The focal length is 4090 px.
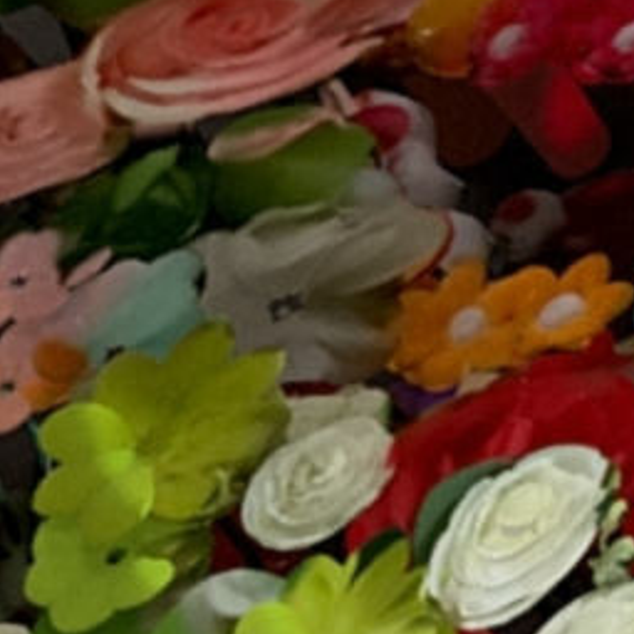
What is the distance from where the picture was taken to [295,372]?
1.156 meters

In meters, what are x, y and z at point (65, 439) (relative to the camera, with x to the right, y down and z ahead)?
(-0.068, 0.033, 1.104)

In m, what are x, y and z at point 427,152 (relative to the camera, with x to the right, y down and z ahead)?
(0.034, -0.050, 1.256)

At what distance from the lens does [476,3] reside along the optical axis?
4.205 feet

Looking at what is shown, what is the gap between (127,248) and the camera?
3.910 ft

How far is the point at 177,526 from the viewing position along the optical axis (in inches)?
42.39

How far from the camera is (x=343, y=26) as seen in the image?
1.185 meters

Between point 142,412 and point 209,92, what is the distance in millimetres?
136

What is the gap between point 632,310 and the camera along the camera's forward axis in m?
1.237

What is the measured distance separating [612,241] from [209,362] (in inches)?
7.88

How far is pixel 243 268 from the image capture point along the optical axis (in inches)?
46.75

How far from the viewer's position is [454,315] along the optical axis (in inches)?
45.77
